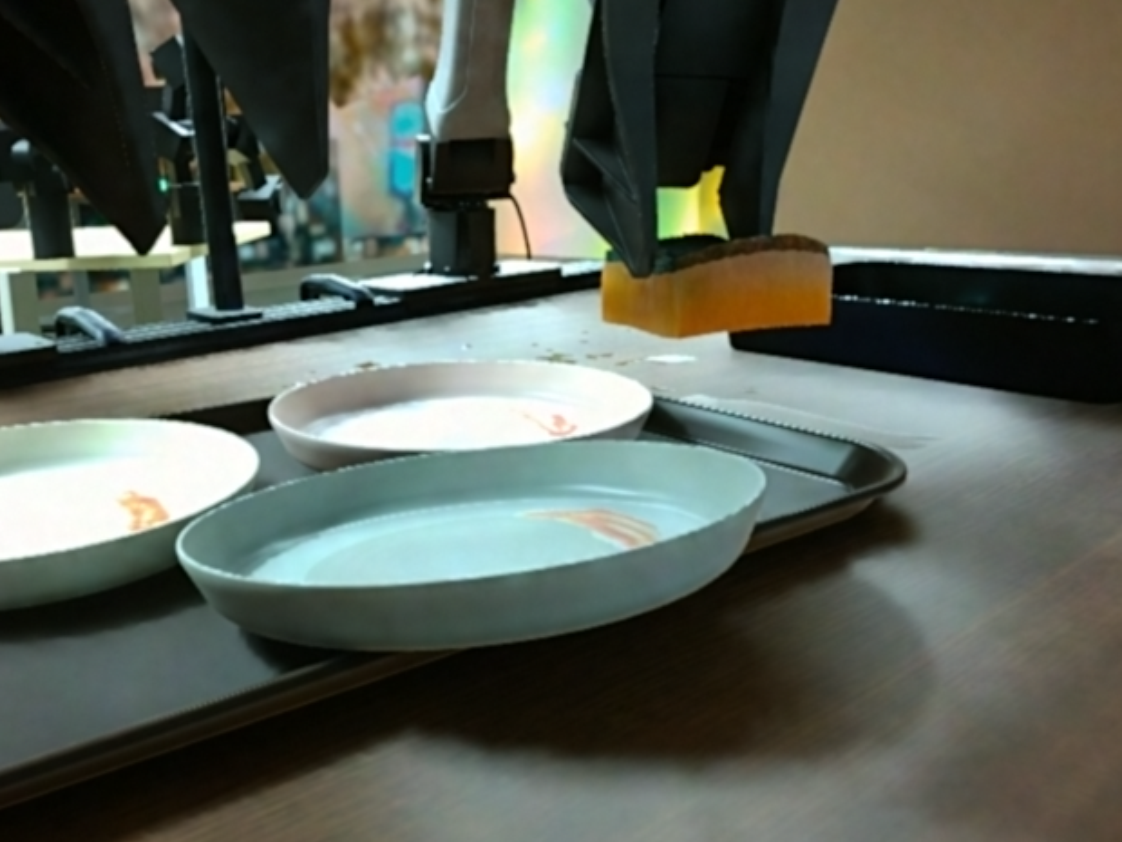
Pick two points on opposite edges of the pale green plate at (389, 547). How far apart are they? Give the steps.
Physical span ≈ 15.4 cm
Edge pixels: (193, 582), (759, 511)
Span in pixels = √((759 - 193)² + (582 - 511)²) = 570 px
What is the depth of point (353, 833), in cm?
23.8
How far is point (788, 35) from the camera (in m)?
0.398
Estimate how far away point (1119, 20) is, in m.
1.027
